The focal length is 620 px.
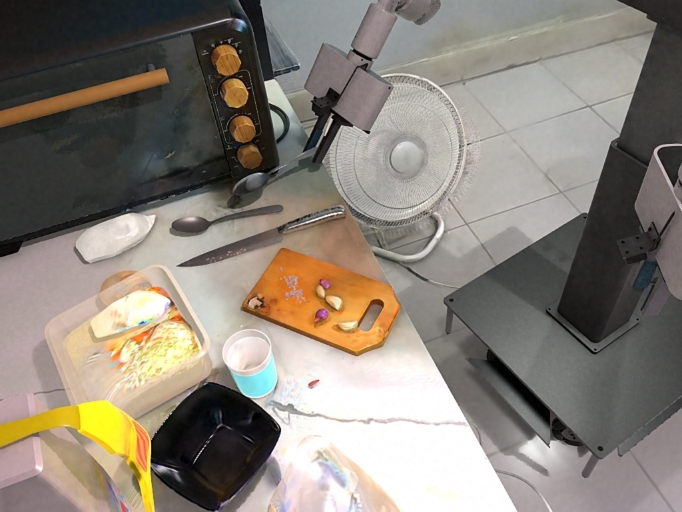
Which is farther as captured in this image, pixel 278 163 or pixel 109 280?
pixel 278 163

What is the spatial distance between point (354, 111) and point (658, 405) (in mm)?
1052

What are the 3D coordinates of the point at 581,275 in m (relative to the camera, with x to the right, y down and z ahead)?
(0.589, 0.046, 1.514)

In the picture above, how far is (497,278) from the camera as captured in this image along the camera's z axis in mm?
1781

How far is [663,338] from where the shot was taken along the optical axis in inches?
63.54

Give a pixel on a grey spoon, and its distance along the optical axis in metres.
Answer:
(260, 179), 1.118 metres

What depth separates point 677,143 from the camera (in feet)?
3.689

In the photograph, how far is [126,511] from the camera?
27.76 inches

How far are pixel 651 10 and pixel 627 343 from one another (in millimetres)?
899

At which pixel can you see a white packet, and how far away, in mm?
(93,243), 1062 mm

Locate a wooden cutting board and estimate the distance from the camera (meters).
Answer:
(357,341), 0.920 meters

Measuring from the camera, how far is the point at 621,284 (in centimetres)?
141.9

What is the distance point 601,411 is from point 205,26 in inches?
48.69

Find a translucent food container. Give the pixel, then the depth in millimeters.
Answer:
(160, 389), 853 millimeters

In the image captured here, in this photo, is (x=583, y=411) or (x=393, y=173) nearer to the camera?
(x=583, y=411)

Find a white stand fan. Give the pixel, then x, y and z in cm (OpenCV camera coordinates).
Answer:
(407, 171), at (21.3, -26.8, 197.2)

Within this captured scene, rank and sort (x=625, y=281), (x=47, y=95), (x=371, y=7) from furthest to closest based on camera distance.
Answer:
(x=625, y=281) > (x=371, y=7) > (x=47, y=95)

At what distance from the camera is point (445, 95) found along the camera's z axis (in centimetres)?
202.3

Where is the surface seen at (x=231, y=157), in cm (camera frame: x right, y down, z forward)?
(-19.9, -18.0, 112.7)

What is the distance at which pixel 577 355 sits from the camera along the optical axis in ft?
5.247

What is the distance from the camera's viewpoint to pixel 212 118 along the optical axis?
3.470 ft

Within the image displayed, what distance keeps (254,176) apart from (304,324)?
1.044ft

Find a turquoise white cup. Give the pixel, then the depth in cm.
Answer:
[243, 361], 90.3 cm
